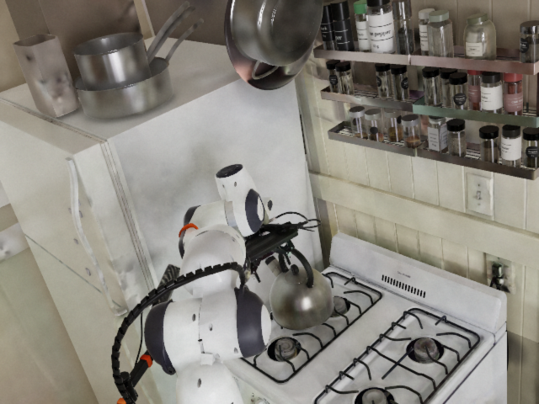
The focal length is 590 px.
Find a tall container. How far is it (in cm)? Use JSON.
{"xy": [54, 100], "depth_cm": 156.2}
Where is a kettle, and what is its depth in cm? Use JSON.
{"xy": [298, 315], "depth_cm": 169.8}
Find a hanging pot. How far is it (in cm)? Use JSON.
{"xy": [255, 39], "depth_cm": 135.5}
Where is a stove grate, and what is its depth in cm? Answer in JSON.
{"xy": [376, 350], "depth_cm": 160.4}
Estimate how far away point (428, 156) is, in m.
1.533
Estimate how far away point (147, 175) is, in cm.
151.6
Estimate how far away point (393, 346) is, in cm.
167.6
